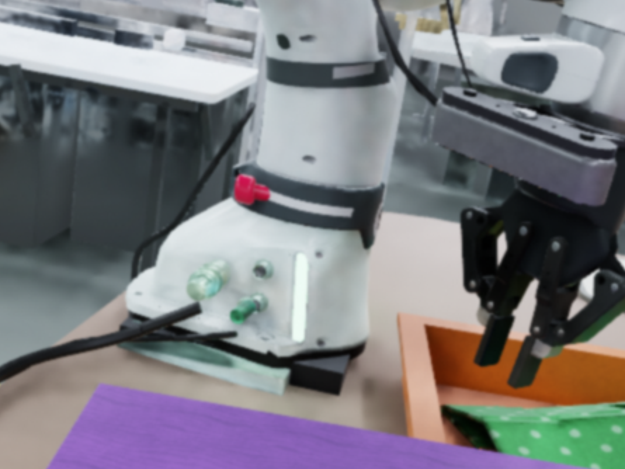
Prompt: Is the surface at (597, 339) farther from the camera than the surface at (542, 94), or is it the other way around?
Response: The surface at (597, 339).

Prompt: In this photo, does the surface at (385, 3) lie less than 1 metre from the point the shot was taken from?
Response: Yep.

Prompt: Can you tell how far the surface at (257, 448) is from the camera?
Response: About 0.546 metres.

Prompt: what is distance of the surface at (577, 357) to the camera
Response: About 0.885 metres.

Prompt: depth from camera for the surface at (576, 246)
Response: About 0.645 metres.

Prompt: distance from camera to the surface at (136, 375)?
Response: About 0.820 metres.

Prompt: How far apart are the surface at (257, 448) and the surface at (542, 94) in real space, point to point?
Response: About 0.268 metres.

